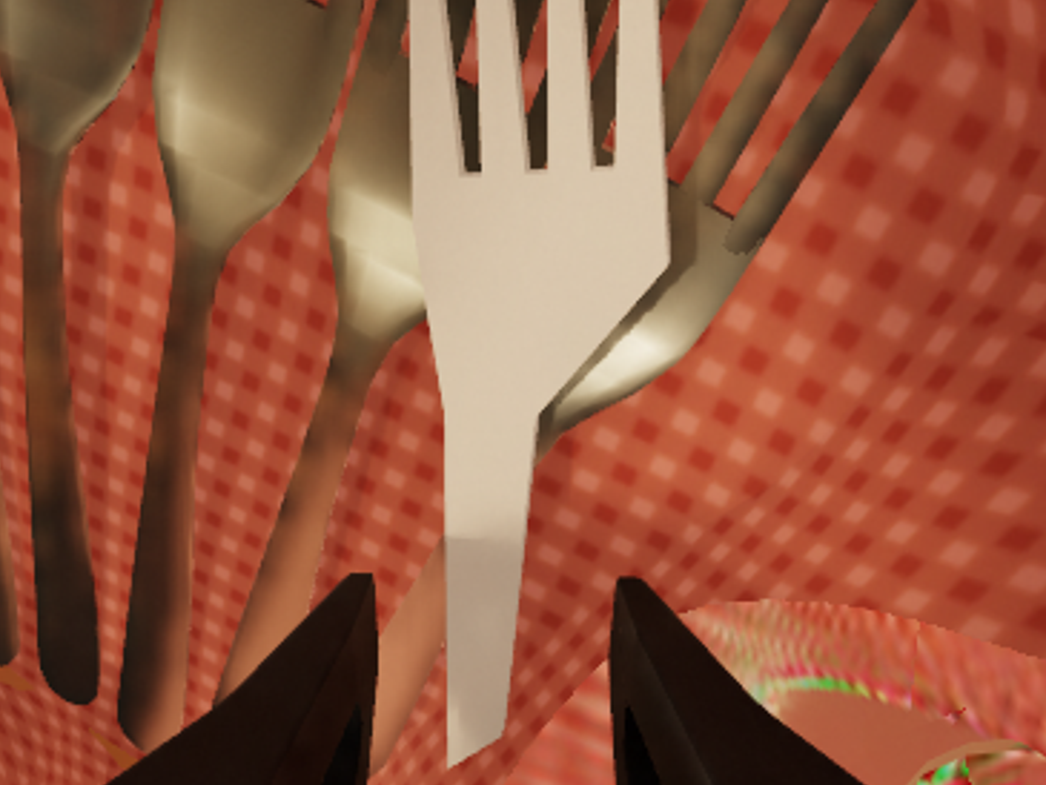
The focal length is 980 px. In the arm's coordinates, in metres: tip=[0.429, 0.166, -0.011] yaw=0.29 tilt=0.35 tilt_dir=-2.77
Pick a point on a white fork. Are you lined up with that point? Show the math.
White fork: at (491, 236)
Going straight down, the gripper lands at: (514, 577)
Offset right in the image ≈ -0.003 m
Offset up in the image ≈ 0.045 m
Image right, in the arm's axes = (cos(yaw), sin(yaw)) = (cos(0.29), sin(0.29)) = (0.958, 0.286)
Image up, in the arm's axes = (-sin(yaw), cos(yaw)) = (-0.286, 0.958)
Move = offset right * image right + offset up * image up = -0.003 * (0.958, 0.286) + 0.045 * (-0.286, 0.958) = (-0.016, 0.042) m
Goal = tip + move = (0.429, 0.166) + (-0.016, 0.042) = (0.413, 0.208) m
Distance to move = sqrt((-0.016)^2 + 0.042^2) = 0.045 m
Lined up (within 0.02 m)? 0.045 >= 0.02, so no
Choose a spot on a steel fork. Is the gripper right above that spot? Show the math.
Steel fork: at (694, 270)
Going straight down, the gripper lands at: (514, 577)
Offset right in the image ≈ 0.016 m
Offset up in the image ≈ 0.040 m
Image right, in the arm's axes = (cos(yaw), sin(yaw)) = (cos(0.29), sin(0.29)) = (0.958, 0.286)
Image up, in the arm's axes = (-sin(yaw), cos(yaw)) = (-0.286, 0.958)
Move = offset right * image right + offset up * image up = 0.016 * (0.958, 0.286) + 0.040 * (-0.286, 0.958) = (0.004, 0.043) m
Goal = tip + move = (0.429, 0.166) + (0.004, 0.043) = (0.433, 0.209) m
Distance to move = sqrt(0.004^2 + 0.043^2) = 0.043 m
Lined up (within 0.02 m)? 0.043 >= 0.02, so no
